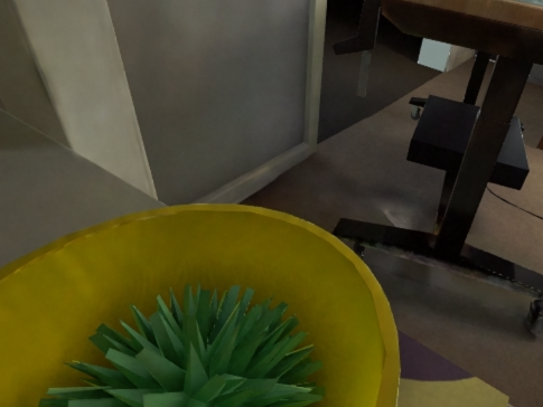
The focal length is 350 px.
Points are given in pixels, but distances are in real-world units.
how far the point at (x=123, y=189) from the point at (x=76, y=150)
roughly 40 millimetres
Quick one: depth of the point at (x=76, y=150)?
roughly 172 millimetres
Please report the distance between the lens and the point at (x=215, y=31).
roughly 892 millimetres
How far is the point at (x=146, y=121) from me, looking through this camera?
roughly 883 millimetres
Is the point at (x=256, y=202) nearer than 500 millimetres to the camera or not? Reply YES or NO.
NO
